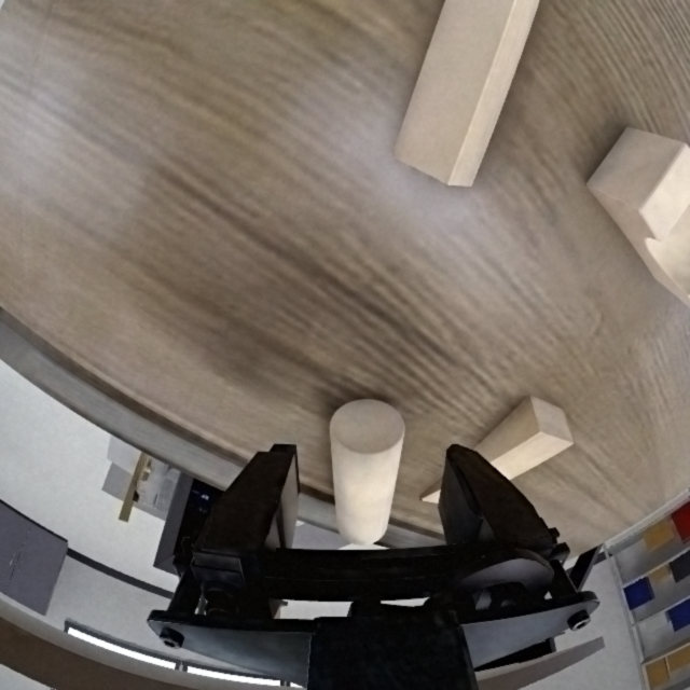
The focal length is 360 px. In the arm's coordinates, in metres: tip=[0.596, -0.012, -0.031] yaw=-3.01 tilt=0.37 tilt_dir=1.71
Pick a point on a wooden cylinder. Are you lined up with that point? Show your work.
Wooden cylinder: at (364, 512)
Where the gripper would land: (365, 395)
Offset right in the image ≈ 0.001 m
Offset up in the image ≈ -0.048 m
Image right, in the arm's axes = (cos(yaw), sin(yaw)) = (cos(-3.01), sin(-3.01)) = (-0.991, -0.131)
Image up, in the arm's axes = (-sin(yaw), cos(yaw)) = (0.131, -0.991)
Move = offset right × image right + offset up × image up = 0.001 × (-0.991, -0.131) + (-0.048) × (0.131, -0.991) = (-0.007, 0.047) m
New position = tip + move = (0.596, -0.012) + (-0.007, 0.047) = (0.589, 0.035) m
Length of the move = √((-0.007)² + 0.047²) = 0.048 m
Lined up (within 0.02 m)? 0.048 ≥ 0.02, so no
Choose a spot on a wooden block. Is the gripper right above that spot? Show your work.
Wooden block: at (535, 439)
Where the gripper would land: (365, 395)
Offset right in the image ≈ 0.076 m
Offset up in the image ≈ -0.011 m
Image right, in the arm's axes = (cos(yaw), sin(yaw)) = (cos(-3.01), sin(-3.01)) = (-0.991, -0.131)
Image up, in the arm's axes = (-sin(yaw), cos(yaw)) = (0.131, -0.991)
Move = offset right × image right + offset up × image up = 0.076 × (-0.991, -0.131) + (-0.011) × (0.131, -0.991) = (-0.077, 0.001) m
New position = tip + move = (0.596, -0.012) + (-0.077, 0.001) = (0.519, -0.011) m
Length of the move = √((-0.077)² + 0.001²) = 0.077 m
Lined up (within 0.02 m)? 0.077 ≥ 0.02, so no
